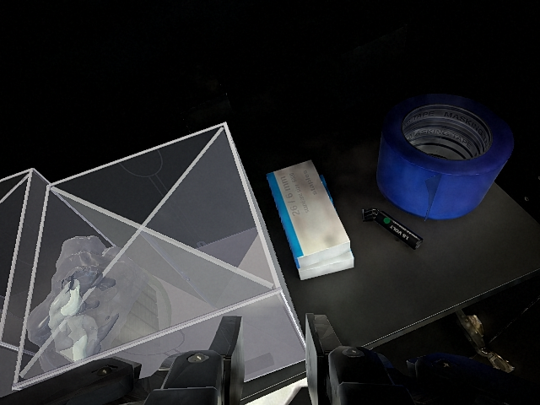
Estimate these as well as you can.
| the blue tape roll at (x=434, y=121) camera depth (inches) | 14.6 |
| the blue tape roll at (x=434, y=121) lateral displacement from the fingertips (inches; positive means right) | 6.9 |
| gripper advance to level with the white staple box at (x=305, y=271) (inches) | 8.2 |
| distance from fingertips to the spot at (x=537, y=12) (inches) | 12.1 |
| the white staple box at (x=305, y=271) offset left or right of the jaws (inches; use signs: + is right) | 1.3 |
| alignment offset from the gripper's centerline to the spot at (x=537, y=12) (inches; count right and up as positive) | 7.8, 7.9 |
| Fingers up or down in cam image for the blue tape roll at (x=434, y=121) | up |
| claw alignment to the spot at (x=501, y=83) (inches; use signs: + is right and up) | 8.2, 6.7 |
